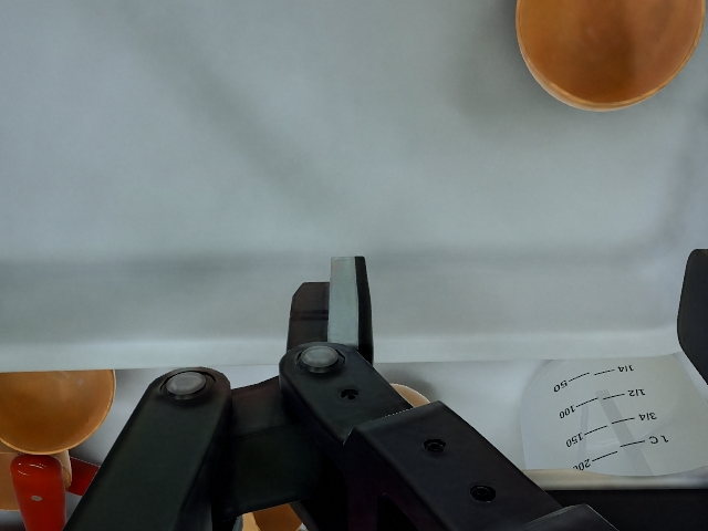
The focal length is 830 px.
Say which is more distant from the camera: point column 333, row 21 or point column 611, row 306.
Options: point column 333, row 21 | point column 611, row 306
point column 611, row 306
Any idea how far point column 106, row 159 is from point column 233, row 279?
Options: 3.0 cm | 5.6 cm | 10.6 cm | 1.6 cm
5.6 cm
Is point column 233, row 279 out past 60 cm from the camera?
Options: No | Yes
No
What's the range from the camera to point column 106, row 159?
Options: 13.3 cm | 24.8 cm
24.8 cm
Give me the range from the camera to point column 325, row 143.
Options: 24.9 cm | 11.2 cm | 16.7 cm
24.9 cm
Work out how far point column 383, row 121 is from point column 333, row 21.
3.4 cm
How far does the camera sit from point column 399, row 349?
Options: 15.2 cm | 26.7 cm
26.7 cm
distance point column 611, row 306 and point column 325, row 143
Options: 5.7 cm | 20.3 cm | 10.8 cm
10.8 cm
